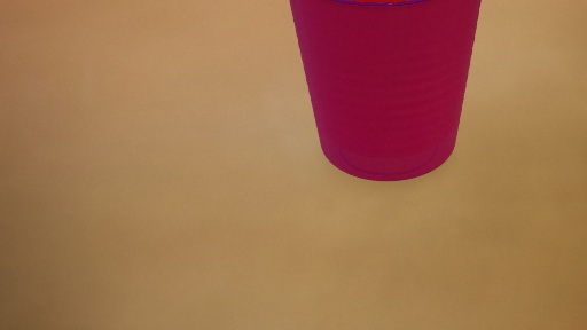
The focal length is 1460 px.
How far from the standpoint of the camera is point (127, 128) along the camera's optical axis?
1.938 ft

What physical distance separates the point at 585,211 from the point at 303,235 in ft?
0.34

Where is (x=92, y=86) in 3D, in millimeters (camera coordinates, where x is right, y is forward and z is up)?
(-86, 620, 33)

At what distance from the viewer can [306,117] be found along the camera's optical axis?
1.939ft

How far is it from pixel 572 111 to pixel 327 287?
145mm

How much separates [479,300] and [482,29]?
188 mm

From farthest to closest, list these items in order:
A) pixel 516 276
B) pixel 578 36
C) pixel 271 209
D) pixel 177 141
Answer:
pixel 578 36 → pixel 177 141 → pixel 271 209 → pixel 516 276

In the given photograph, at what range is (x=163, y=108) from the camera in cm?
60.3

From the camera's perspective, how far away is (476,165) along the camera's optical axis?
0.56 meters

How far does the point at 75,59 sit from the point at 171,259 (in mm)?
156

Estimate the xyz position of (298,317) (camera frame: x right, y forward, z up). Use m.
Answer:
(0.002, 0.487, -0.051)

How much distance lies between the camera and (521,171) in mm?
551

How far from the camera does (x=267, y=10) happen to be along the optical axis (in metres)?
0.67

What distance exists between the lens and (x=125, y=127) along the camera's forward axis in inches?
23.29

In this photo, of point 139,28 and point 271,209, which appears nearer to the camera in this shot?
point 271,209

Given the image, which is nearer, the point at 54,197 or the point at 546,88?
the point at 54,197

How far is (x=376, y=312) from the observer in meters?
0.49
